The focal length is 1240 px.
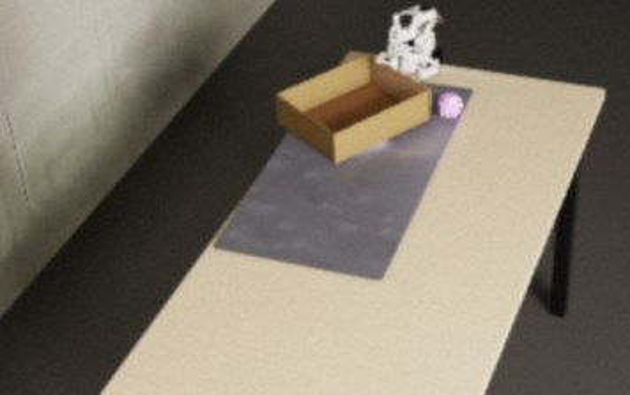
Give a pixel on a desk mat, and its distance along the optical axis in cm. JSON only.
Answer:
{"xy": [317, 209], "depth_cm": 288.2}

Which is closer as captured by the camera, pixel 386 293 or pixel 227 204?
pixel 386 293

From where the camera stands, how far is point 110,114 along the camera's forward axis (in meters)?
4.156

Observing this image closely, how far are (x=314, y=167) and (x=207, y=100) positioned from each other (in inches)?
68.67

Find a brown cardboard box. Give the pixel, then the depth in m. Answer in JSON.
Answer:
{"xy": [333, 124], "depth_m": 3.157}

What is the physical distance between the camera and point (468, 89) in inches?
128.47

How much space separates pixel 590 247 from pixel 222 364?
1741 mm

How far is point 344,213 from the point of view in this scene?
2.866 m

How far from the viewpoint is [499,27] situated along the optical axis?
16.415 ft

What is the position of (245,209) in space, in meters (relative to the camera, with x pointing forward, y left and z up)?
(2.896, 0.163, -0.029)

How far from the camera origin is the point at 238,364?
2491 mm

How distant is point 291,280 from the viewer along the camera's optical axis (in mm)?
2689

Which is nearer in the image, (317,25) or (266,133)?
(266,133)

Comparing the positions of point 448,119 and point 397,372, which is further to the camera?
point 448,119

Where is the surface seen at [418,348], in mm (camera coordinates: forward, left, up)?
(2504, -207, -302)

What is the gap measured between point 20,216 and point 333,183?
1235 mm

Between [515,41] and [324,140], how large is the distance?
2089 millimetres

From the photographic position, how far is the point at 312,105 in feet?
10.571

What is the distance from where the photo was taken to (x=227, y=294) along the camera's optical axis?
2662 mm
